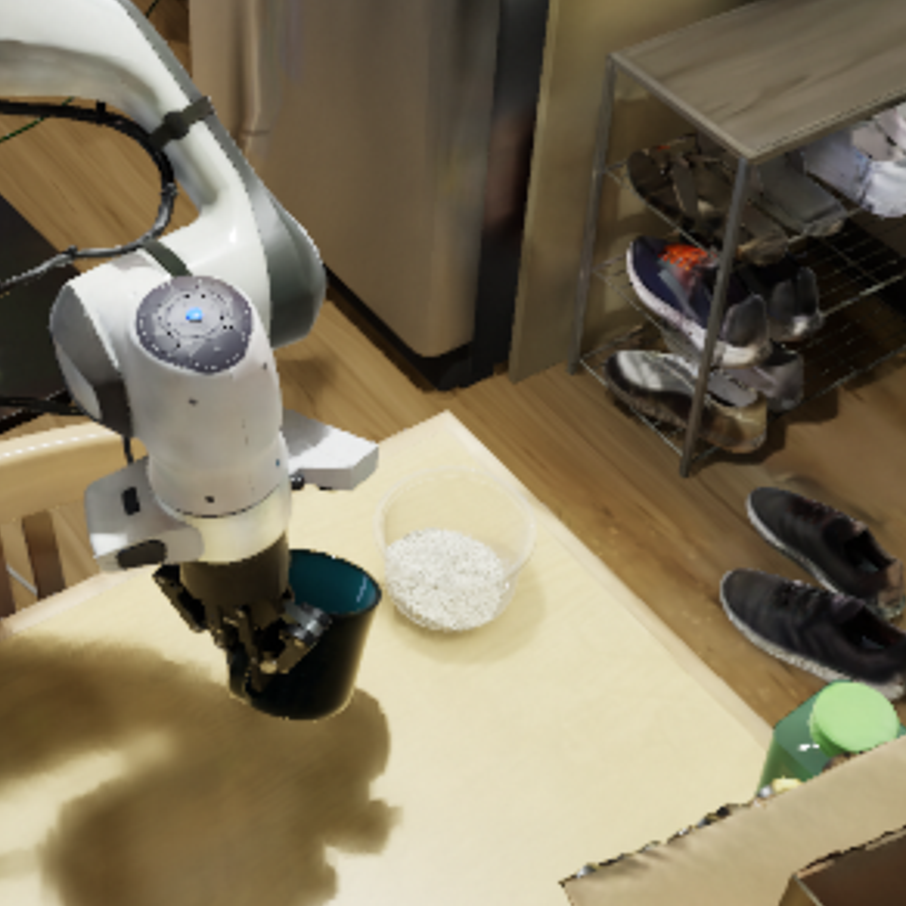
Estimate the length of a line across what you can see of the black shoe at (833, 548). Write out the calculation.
Physical span ≈ 27.5 cm
Opposite edges: (748, 501), (905, 589)
Apparent span = sqrt((905 - 748)^2 + (589 - 501)^2) = 180 px
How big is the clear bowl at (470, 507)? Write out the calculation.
Physical span ≈ 14.3 cm
Opposite edges: (454, 466), (454, 629)
Apparent span = 629 - 466 = 163 px
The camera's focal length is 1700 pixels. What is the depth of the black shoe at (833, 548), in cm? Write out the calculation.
Distance = focal length * physical span / apparent span = 1700 * 27.5 / 180 = 259.7 cm
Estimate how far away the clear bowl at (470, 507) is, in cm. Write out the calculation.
Distance = focal length * physical span / apparent span = 1700 * 14.3 / 163 = 149.1 cm
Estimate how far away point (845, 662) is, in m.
2.376
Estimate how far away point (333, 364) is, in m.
2.824
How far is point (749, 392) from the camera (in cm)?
270.2
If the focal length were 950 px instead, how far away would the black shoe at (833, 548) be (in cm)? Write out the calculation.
Distance = focal length * physical span / apparent span = 950 * 27.5 / 180 = 145.1 cm
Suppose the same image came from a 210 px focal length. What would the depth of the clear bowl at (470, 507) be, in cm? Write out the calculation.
Distance = focal length * physical span / apparent span = 210 * 14.3 / 163 = 18.4 cm
